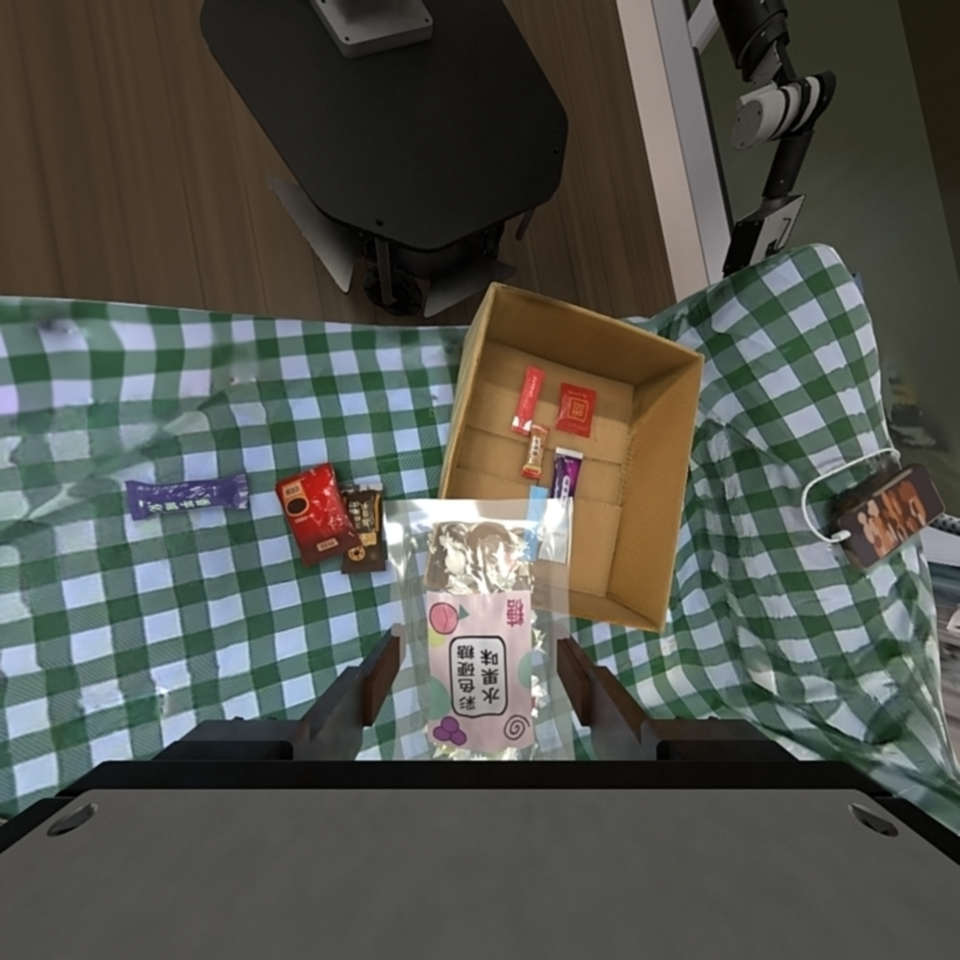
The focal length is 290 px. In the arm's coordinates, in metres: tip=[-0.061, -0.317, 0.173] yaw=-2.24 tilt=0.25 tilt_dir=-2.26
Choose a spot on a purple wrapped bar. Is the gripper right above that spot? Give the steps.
Purple wrapped bar: at (139, 506)
Where the gripper would land: (436, 556)
Offset right in the image ≈ -0.311 m
Offset up in the image ≈ 0.063 m
Image right, in the arm's axes = (cos(yaw), sin(yaw)) = (cos(-2.24), sin(-2.24)) = (-0.620, -0.784)
Image up, in the arm's axes = (-sin(yaw), cos(yaw)) = (0.784, -0.620)
Move = offset right × image right + offset up × image up = -0.311 × (-0.620, -0.784) + 0.063 × (0.784, -0.620) = (0.242, 0.205) m
Goal = tip + move = (-0.061, -0.317) + (0.242, 0.205) = (0.181, -0.112) m
Length of the move = √(0.242² + 0.205²) = 0.317 m
Lined up (within 0.02 m)? 0.317 ≥ 0.02, so no
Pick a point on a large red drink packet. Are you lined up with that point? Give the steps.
Large red drink packet: at (311, 496)
Where the gripper would land: (436, 556)
Offset right in the image ≈ -0.144 m
Offset up in the image ≈ 0.074 m
Image right, in the arm's axes = (cos(yaw), sin(yaw)) = (cos(-2.24), sin(-2.24)) = (-0.620, -0.784)
Image up, in the arm's axes = (-sin(yaw), cos(yaw)) = (0.784, -0.620)
Move = offset right × image right + offset up × image up = -0.144 × (-0.620, -0.784) + 0.074 × (0.784, -0.620) = (0.147, 0.067) m
Goal = tip + move = (-0.061, -0.317) + (0.147, 0.067) = (0.086, -0.250) m
Length of the move = √(0.147² + 0.067²) = 0.162 m
Lined up (within 0.02 m)? 0.162 ≥ 0.02, so no
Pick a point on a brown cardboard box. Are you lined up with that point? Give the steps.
Brown cardboard box: at (636, 383)
Where the gripper would land: (436, 556)
Offset right in the image ≈ 0.294 m
Offset up in the image ≈ 0.241 m
Image right, in the arm's axes = (cos(yaw), sin(yaw)) = (cos(-2.24), sin(-2.24)) = (-0.620, -0.784)
Image up, in the arm's axes = (-sin(yaw), cos(yaw)) = (0.784, -0.620)
Move = offset right × image right + offset up × image up = 0.294 × (-0.620, -0.784) + 0.241 × (0.784, -0.620) = (0.007, -0.380) m
Goal = tip + move = (-0.061, -0.317) + (0.007, -0.380) = (-0.054, -0.697) m
Length of the move = √(0.007² + (-0.380)²) = 0.380 m
Lined up (within 0.02 m)? 0.380 ≥ 0.02, so no
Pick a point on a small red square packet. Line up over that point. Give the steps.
Small red square packet: at (573, 416)
Where the gripper would land: (436, 556)
Offset right in the image ≈ 0.188 m
Offset up in the image ≈ 0.185 m
Image right, in the arm's axes = (cos(yaw), sin(yaw)) = (cos(-2.24), sin(-2.24)) = (-0.620, -0.784)
Image up, in the arm's axes = (-sin(yaw), cos(yaw)) = (0.784, -0.620)
Move = offset right × image right + offset up × image up = 0.188 × (-0.620, -0.784) + 0.185 × (0.784, -0.620) = (0.028, -0.262) m
Goal = tip + move = (-0.061, -0.317) + (0.028, -0.262) = (-0.033, -0.579) m
Length of the move = √(0.028² + (-0.262)²) = 0.263 m
Lined up to begin with (within 0.02 m)? 0.263 ≥ 0.02, so no
